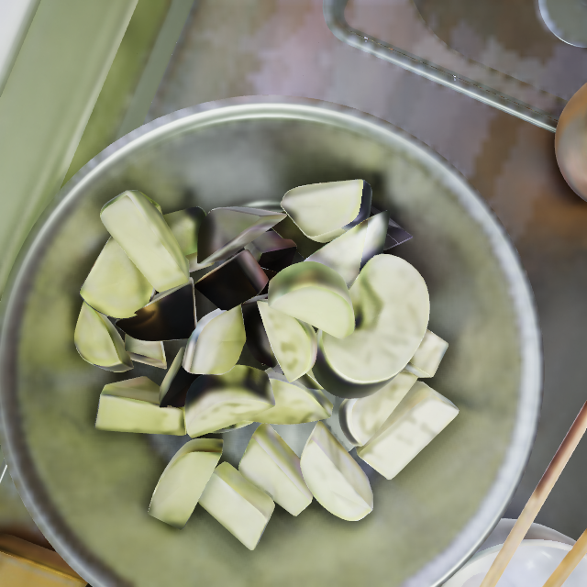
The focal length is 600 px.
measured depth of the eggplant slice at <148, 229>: 29.7 cm
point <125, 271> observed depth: 31.3 cm
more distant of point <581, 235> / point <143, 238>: point <581, 235>
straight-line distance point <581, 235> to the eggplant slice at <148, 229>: 25.9 cm
